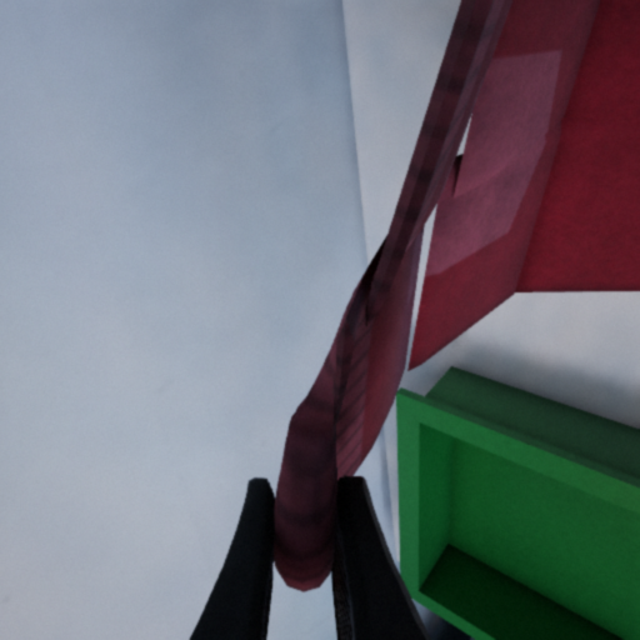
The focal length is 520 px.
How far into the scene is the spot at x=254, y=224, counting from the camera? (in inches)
Around 14 inches.
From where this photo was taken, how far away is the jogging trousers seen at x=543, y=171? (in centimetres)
21 centimetres from the camera.
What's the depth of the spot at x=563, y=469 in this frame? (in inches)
Looks like 14 inches.
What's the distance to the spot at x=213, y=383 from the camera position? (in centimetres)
37 centimetres or so.
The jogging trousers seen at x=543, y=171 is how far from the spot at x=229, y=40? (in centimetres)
The distance is about 21 centimetres.
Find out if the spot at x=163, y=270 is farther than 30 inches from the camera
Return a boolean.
False
